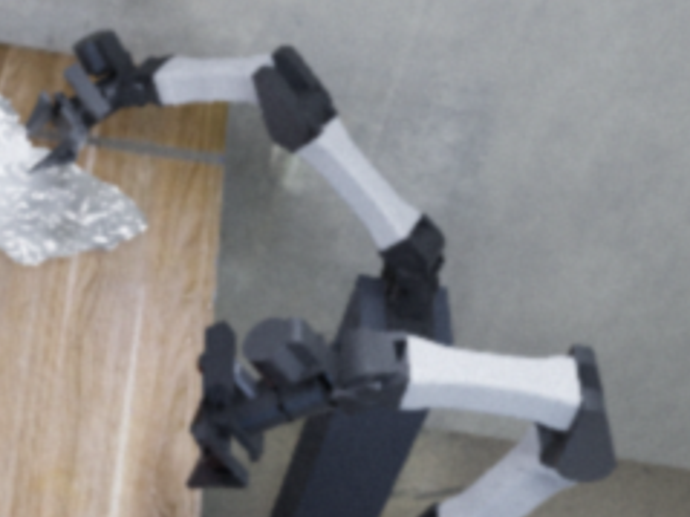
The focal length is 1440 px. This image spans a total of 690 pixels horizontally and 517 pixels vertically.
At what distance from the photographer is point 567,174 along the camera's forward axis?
2.714 metres

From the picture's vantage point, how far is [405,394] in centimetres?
154.8

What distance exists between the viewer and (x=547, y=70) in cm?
254.9

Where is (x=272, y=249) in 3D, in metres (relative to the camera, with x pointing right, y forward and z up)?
(-0.143, 2.835, 0.017)

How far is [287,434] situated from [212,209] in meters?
0.921

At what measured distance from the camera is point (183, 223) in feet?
7.430

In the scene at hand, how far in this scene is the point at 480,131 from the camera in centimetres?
263.9

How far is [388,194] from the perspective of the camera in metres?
2.126

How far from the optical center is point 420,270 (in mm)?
2138

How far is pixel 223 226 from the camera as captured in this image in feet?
9.153

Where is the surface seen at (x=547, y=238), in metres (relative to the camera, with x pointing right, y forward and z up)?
(0.370, 2.825, 0.039)

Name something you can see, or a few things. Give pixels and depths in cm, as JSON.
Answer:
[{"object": "silver aluminum foil", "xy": [73, 218], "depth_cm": 220.5}]
